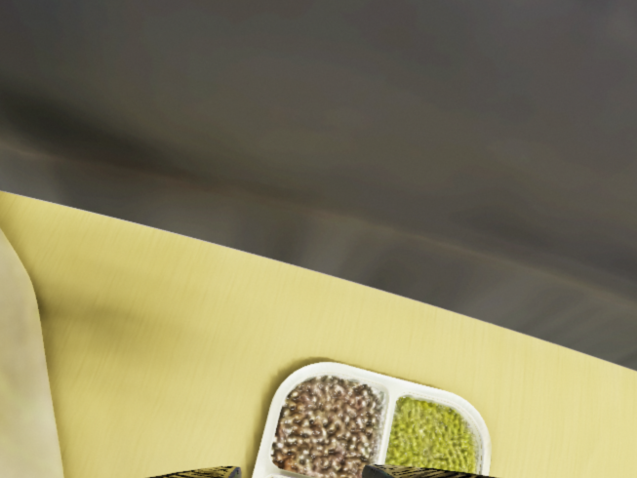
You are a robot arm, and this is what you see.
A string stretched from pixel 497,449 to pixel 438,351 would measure 91 mm.
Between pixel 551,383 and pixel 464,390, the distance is 86 mm.
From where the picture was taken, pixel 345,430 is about 348 mm away.
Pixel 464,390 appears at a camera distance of 396 mm.
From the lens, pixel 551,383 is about 413 mm away.
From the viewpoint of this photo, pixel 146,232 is 420 mm away.
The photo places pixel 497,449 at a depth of 375 mm.
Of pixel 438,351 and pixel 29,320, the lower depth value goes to pixel 29,320.
